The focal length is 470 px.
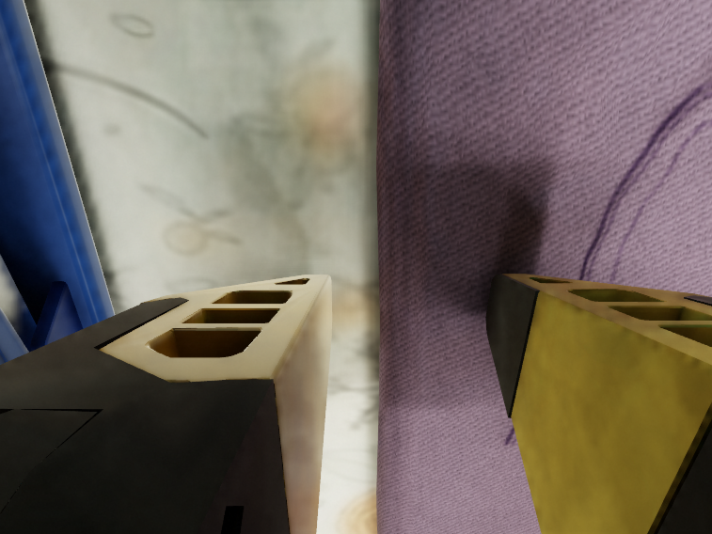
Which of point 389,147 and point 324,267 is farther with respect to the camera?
point 324,267

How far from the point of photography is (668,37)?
8.0 cm

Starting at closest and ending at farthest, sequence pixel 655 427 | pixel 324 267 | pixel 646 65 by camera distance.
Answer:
pixel 655 427
pixel 646 65
pixel 324 267

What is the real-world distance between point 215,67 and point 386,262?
0.166 ft

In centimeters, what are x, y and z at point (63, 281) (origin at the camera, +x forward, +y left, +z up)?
(9.5, 5.9, -0.3)

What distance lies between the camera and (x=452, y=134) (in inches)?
3.38

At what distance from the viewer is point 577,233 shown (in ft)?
0.321

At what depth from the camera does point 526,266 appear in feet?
0.331

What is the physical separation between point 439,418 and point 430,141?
0.240 feet

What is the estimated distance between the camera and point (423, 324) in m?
0.107

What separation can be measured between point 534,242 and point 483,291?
0.050 feet

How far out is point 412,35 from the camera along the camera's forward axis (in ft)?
0.255

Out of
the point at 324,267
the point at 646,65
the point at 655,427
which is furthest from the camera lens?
the point at 324,267

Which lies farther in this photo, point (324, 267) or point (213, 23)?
point (324, 267)

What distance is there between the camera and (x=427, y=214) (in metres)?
0.094

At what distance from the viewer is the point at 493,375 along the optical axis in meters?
0.116

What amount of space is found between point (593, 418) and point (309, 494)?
0.133 feet

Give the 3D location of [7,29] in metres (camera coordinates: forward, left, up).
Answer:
(0.073, 0.055, 0.037)

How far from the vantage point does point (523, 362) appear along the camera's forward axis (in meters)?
0.085

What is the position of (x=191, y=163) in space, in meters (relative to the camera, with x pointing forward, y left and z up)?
(0.094, 0.033, 0.021)

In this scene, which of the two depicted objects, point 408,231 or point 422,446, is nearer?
point 408,231

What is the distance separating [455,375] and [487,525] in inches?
2.58
